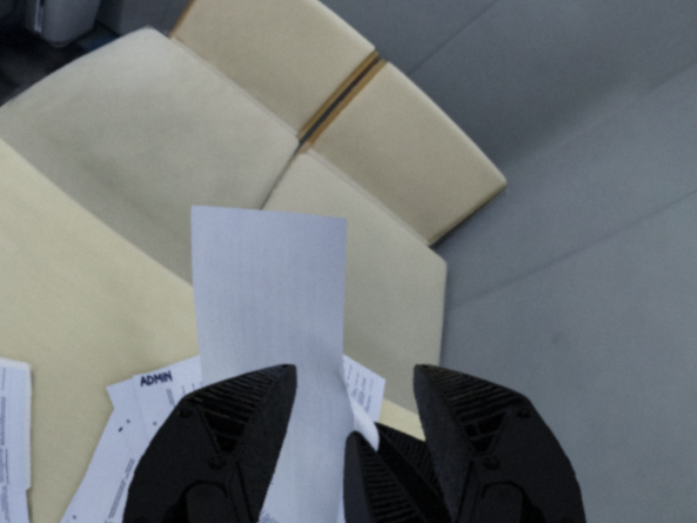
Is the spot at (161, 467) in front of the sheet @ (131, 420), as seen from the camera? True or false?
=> True.
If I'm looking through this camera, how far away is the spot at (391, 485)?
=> 16.4 centimetres.
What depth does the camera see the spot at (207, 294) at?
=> 30.9 centimetres.
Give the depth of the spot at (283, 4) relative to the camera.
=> 108.4 centimetres.
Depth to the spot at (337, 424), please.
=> 20.4 centimetres.
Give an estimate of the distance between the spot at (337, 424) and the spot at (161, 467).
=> 14.8 centimetres.
